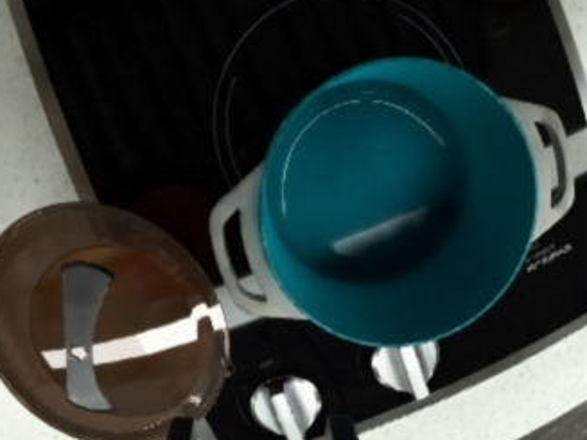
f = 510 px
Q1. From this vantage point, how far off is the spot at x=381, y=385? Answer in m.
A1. 0.295

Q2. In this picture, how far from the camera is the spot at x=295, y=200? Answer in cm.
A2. 26.5

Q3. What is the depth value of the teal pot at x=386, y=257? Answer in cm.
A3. 27.5

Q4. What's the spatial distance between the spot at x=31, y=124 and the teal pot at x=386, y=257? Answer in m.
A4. 0.210

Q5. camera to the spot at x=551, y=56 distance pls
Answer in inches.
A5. 10.3

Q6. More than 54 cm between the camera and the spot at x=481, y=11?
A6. No.

